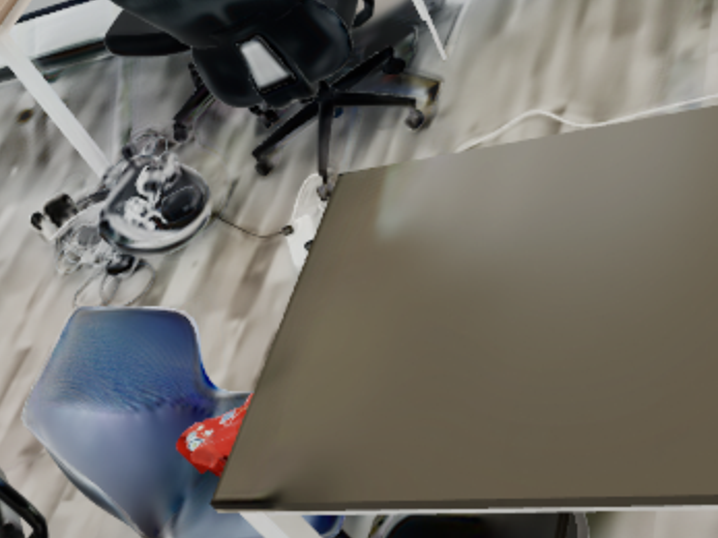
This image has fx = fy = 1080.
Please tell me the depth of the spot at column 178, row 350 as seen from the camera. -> 2.38 m
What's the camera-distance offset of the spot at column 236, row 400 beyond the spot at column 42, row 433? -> 0.37 m
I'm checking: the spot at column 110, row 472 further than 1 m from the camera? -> yes
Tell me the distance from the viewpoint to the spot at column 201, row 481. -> 2.30 m
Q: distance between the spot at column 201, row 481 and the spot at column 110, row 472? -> 0.21 m
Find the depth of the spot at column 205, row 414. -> 2.41 m
